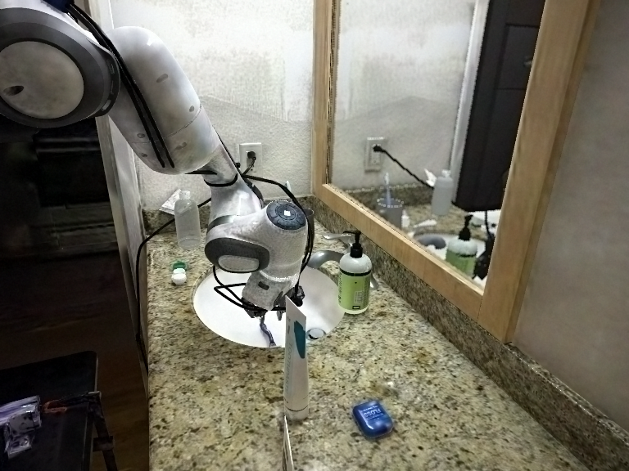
Compare the translucent bottle @ (186, 210) with the tall white tube @ (300, 398): which one is closer to the camera?
tall white tube
Please report the distance between the lens and the surface at (137, 268). Use cm.
121.5
How far does the green bottle @ (360, 269) lie from the point of view of this shot, in cm?
82.1
Camera-to-surface at (62, 2) range, in cm?
39.6
Can you tell me whether the blue floss box @ (380, 424) or the black power cord @ (138, 338) is closer to the camera?
blue floss box
How distant is the tall white tube @ (300, 398) from the blue floss box @ (380, 424), in cm?
12.2
